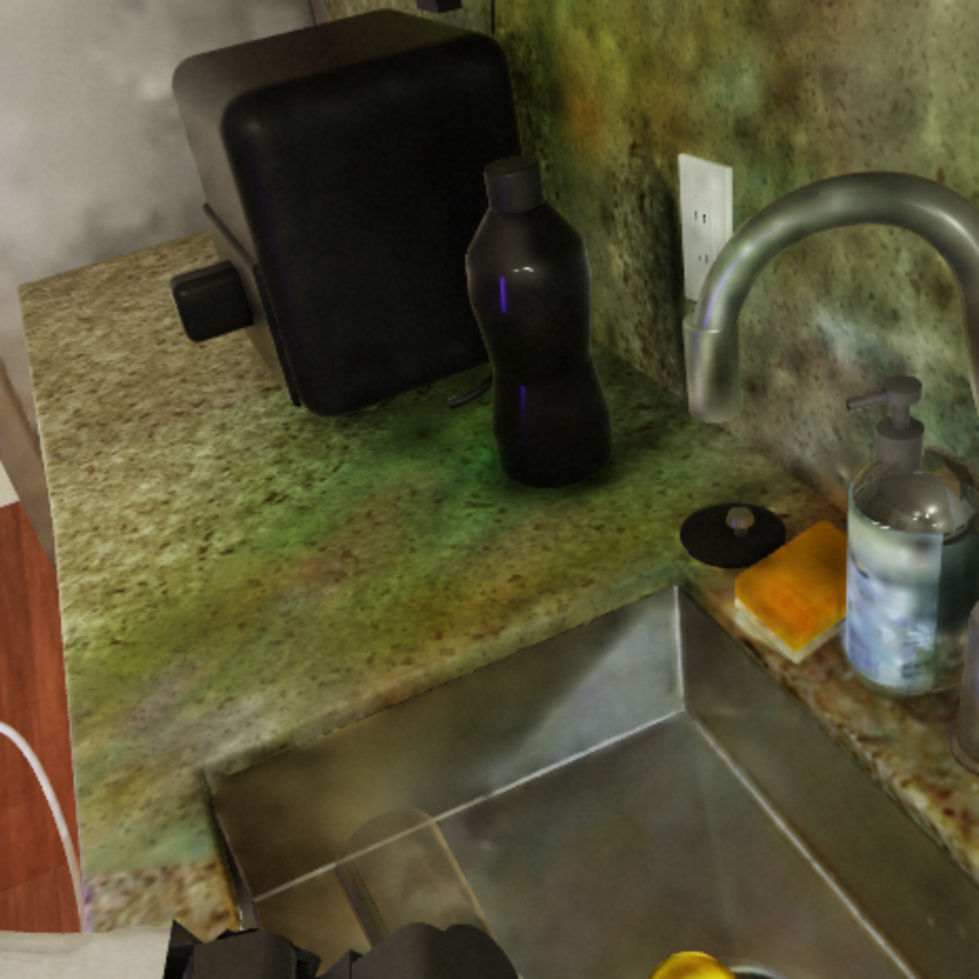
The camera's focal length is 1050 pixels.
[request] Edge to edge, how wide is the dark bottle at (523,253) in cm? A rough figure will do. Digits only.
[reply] 9
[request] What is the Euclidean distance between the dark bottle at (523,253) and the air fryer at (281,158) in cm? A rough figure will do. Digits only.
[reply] 27
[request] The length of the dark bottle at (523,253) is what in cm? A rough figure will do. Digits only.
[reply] 25
